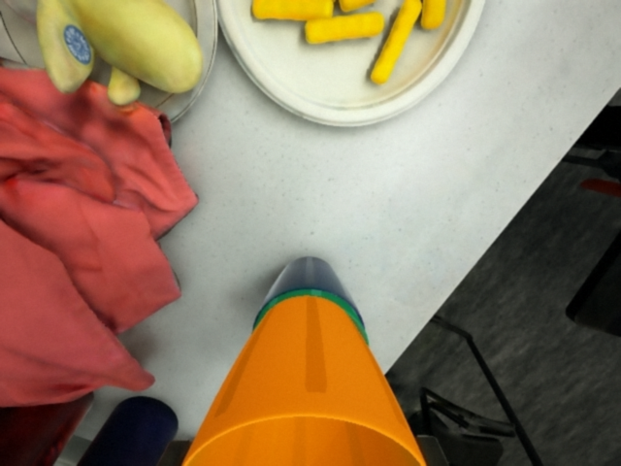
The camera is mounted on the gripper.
How far from the camera would you say the spot at x=499, y=261 is? In cm, please.
125.1 cm

How far from the camera would you say the yellow french fry at pixel x=314, y=30 is? In cm, please.
20.9 cm

How far from the camera would you say the dark blue cup at pixel x=312, y=277 is? In cm, please.
22.2 cm

How far from the camera would you say the yellow plush toy at pixel x=126, y=29 is? In cm, please.
16.7 cm

